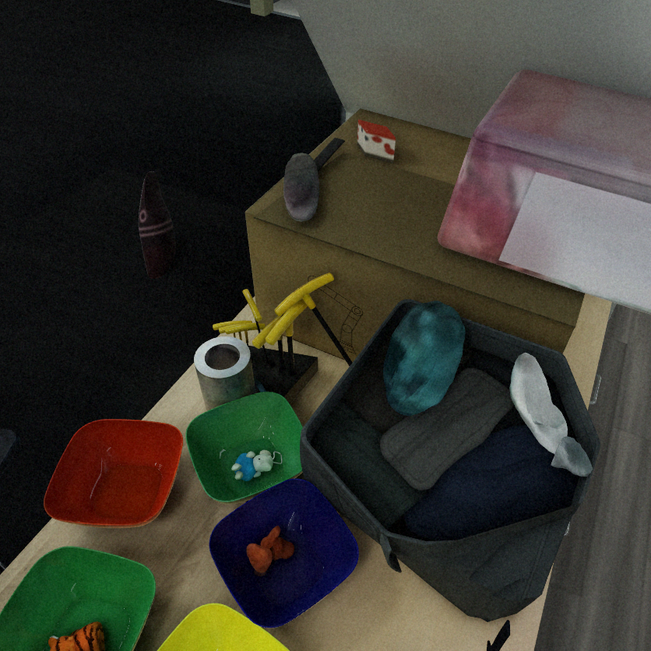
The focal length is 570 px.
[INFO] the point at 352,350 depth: 1.227 metres
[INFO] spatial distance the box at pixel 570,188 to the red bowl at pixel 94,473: 0.940 metres
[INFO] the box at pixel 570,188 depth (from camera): 0.818 metres
